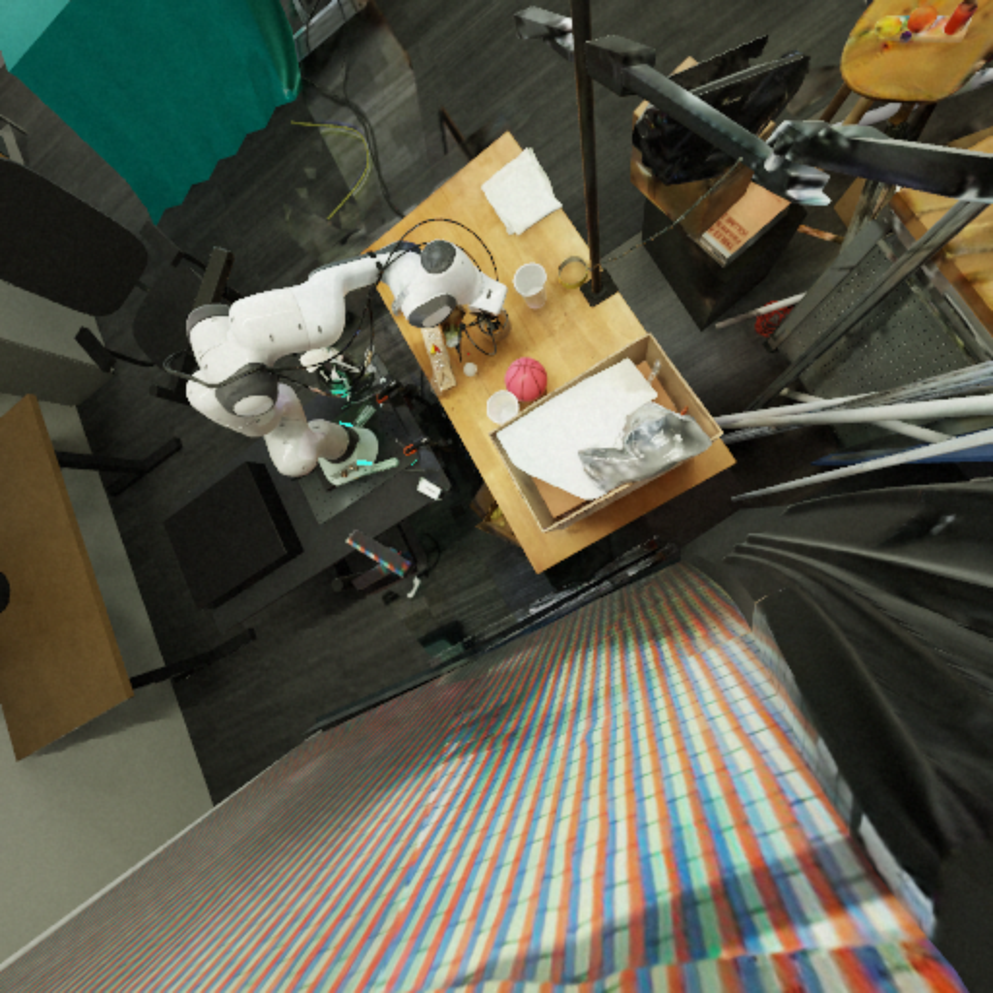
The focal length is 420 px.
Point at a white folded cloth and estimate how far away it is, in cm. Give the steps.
Pixel: (520, 194)
Edge pixels: (494, 208), (546, 177)
Span in pixels = sqrt((546 - 494)**2 + (208 - 177)**2) = 61 px
Physical span ~ 16.9 cm
Distance from the camera = focal length * physical span / span in pixels = 420 * 16.9 / 61 = 116.4 cm
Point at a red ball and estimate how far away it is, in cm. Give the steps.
Pixel: (528, 379)
Edge pixels: (512, 364), (540, 393)
Span in pixels = sqrt((540 - 512)**2 + (393 - 364)**2) = 40 px
Physical span ~ 10.8 cm
Distance from the camera = focal length * physical span / span in pixels = 420 * 10.8 / 40 = 113.4 cm
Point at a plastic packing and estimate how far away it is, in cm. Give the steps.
Pixel: (617, 450)
Edge pixels: (529, 473), (672, 401)
Span in pixels = sqrt((672 - 529)**2 + (473 - 401)**2) = 160 px
Physical span ~ 34.1 cm
Distance from the camera = focal length * physical span / span in pixels = 420 * 34.1 / 160 = 89.5 cm
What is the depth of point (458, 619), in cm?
212.4
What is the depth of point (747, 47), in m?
1.156
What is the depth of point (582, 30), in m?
0.532
